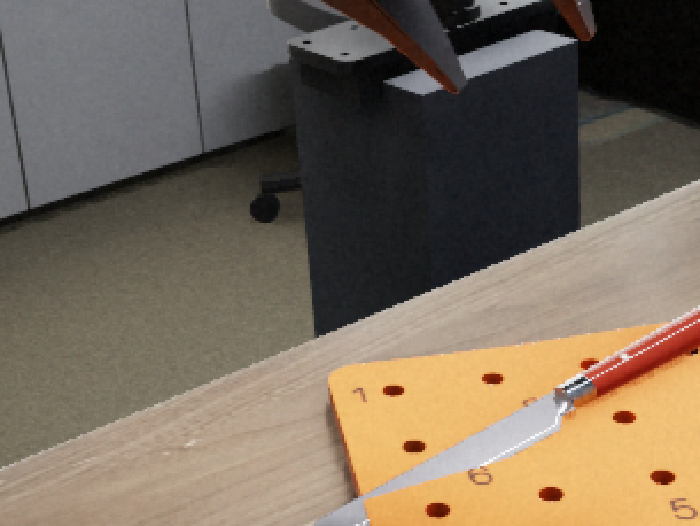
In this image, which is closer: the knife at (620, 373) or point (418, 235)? the knife at (620, 373)
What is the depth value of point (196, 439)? 574mm
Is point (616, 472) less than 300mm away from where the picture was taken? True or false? false
